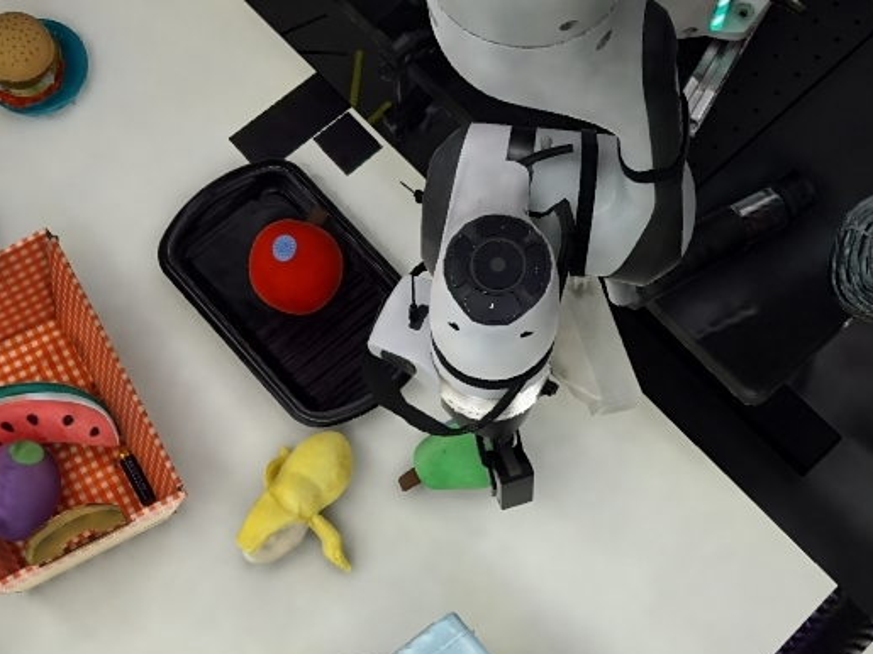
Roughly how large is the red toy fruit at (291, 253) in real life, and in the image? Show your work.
Physical span ≈ 8.3 cm
Opposite edges: (280, 220), (311, 313)
Apparent span = √((311 - 280)² + (313 - 220)²) = 98 px
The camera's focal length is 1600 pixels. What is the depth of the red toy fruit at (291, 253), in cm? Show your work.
Depth = focal length · physical span / apparent span = 1600 · 8.3 / 98 = 135.5 cm
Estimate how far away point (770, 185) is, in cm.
133.7
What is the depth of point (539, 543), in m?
1.35
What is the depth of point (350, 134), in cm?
146.8
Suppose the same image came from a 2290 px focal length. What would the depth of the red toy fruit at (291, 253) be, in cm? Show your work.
Depth = focal length · physical span / apparent span = 2290 · 8.3 / 98 = 193.9 cm
